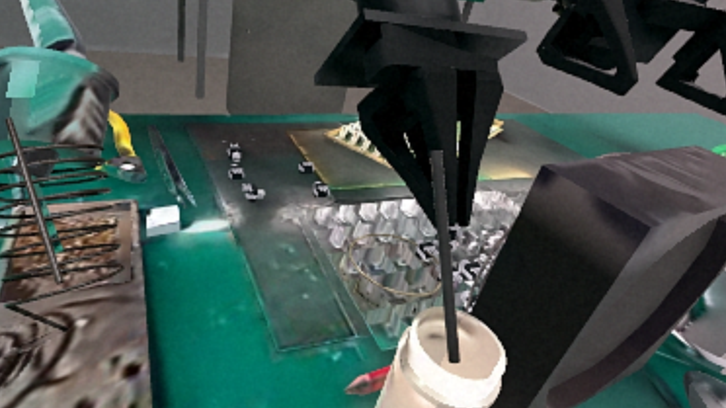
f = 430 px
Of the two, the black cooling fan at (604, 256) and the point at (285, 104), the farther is the point at (285, 104).
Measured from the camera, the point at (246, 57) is 611 mm away.
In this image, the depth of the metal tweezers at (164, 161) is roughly 321 mm.
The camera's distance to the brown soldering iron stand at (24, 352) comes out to 160 mm.
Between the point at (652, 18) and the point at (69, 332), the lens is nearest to the point at (69, 332).
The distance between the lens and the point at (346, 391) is 196 mm.
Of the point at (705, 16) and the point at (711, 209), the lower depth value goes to the point at (711, 209).
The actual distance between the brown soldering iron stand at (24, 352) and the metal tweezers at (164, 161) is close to 187 mm.
